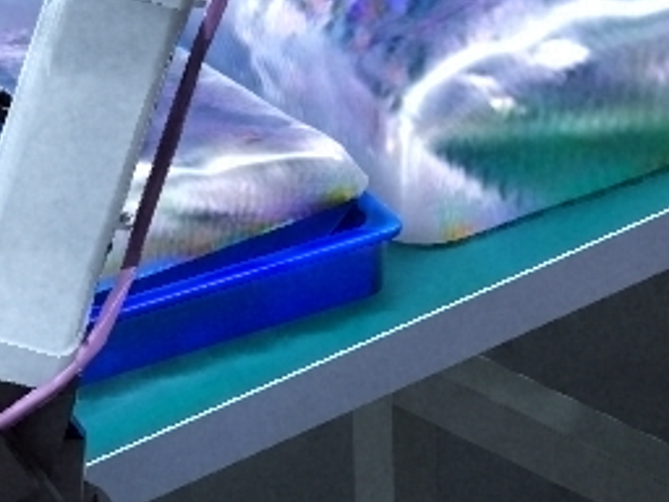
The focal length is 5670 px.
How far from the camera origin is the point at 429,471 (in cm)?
393.3

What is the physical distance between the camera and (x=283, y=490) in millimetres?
4082

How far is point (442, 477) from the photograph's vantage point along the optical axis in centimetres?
409.4

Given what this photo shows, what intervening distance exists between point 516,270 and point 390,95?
10.7cm

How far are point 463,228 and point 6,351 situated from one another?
1.679ft

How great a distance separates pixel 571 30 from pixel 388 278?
0.172 m

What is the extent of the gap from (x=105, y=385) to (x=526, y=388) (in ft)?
3.980

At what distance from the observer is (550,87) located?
277.4cm

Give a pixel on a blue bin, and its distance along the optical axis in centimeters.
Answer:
[359, 249], 267.7 centimeters

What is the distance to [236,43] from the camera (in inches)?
111.92

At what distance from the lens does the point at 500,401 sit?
379.6 centimetres

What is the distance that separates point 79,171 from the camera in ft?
7.379

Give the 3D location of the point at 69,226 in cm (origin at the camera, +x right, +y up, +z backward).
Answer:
(-10.6, 1.0, -226.0)

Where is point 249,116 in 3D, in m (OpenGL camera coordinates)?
(-0.040, 0.064, -2.703)

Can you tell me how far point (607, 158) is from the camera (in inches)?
110.00
